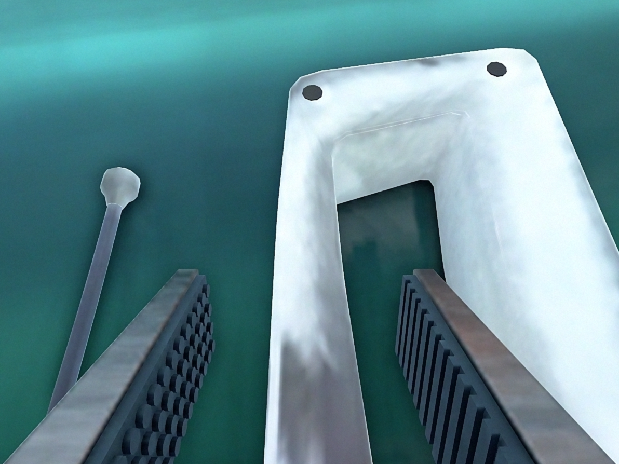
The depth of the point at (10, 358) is 120mm.
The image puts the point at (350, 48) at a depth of 178mm.
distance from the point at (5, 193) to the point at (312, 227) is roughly 130mm
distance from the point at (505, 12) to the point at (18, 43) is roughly 235mm
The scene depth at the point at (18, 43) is 176mm.
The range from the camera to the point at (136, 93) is 165mm.
